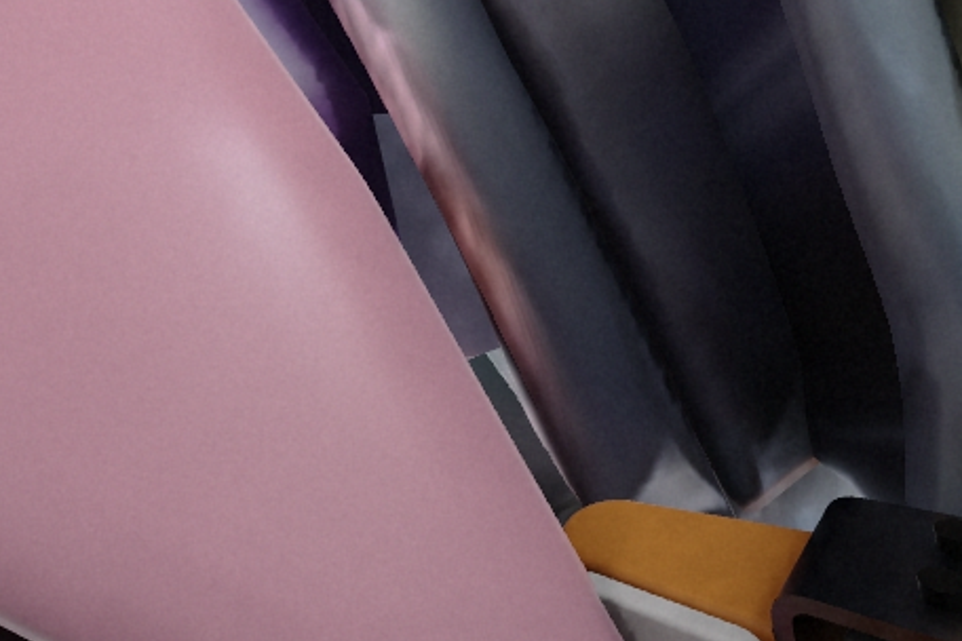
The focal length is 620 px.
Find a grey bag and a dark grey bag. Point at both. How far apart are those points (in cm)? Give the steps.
Grey bag: at (528, 256), depth ≈ 15.7 cm
Dark grey bag: at (583, 81), depth ≈ 15.5 cm
Difference in the image plane ≈ 4.6 cm
Depth difference = 15.7 − 15.5 = 0.2 cm
Total distance = √(difference in the image plane² + depth difference²) = √(4.6² + 0.2²) = 4.6 cm
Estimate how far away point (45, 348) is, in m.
0.07
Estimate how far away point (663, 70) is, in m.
0.16
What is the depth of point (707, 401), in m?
0.17
